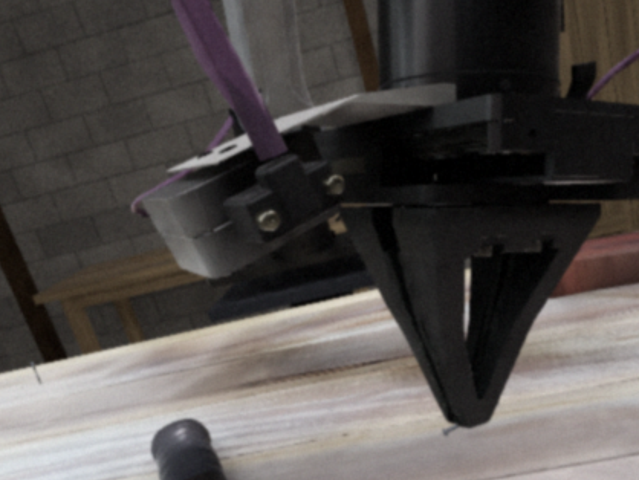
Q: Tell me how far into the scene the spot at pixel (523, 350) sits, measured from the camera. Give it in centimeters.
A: 34.4
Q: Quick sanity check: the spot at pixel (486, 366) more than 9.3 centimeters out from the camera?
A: Yes
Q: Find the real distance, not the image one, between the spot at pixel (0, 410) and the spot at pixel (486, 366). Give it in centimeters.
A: 45.3
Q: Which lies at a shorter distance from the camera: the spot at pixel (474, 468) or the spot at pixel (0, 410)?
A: spot at pixel (474, 468)
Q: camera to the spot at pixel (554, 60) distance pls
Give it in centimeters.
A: 17.9
